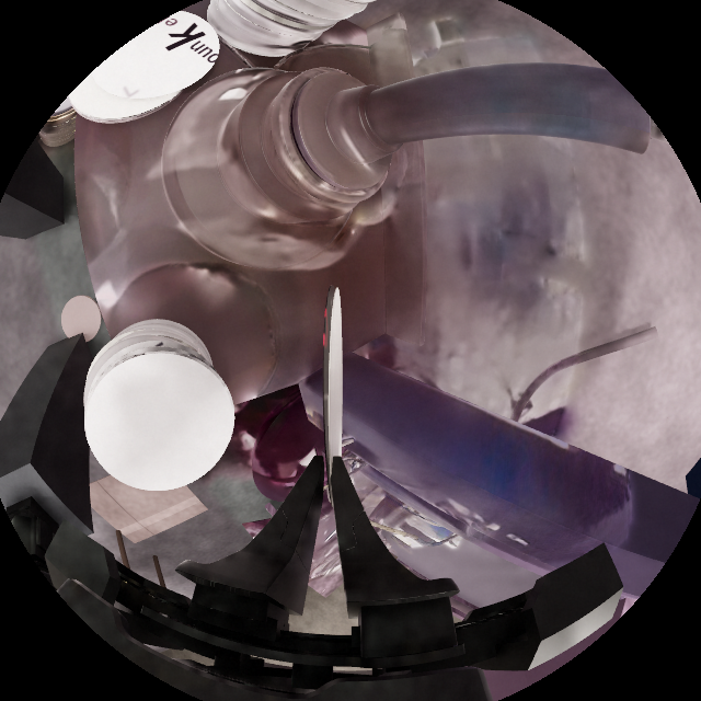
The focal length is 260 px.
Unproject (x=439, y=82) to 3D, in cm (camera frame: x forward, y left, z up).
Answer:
(8.5, -5.0, 15.0)

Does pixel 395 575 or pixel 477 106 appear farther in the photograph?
pixel 477 106

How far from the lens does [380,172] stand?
0.19m

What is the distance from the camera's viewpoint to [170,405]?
0.17 metres

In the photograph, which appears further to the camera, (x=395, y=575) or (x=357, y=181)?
(x=357, y=181)

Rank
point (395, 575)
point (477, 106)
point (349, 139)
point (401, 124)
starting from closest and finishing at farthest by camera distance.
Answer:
point (395, 575)
point (477, 106)
point (401, 124)
point (349, 139)

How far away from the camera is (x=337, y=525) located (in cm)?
7.5

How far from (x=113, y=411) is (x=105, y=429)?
19 millimetres

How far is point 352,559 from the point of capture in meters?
0.06

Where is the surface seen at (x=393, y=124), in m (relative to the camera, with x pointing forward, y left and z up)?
(0.122, -0.028, 0.144)

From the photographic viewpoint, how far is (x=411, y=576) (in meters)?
0.05

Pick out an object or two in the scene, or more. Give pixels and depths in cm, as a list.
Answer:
- white round disc (186, 344): 20.7 cm
- plain white lid (162, 409): 16.7 cm

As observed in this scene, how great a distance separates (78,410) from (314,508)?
57.1cm

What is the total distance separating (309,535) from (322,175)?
0.698 feet

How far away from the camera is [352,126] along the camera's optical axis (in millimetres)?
131

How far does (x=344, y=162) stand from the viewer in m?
0.16

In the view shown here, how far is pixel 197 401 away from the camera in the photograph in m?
0.19

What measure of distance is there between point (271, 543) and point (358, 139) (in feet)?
0.73
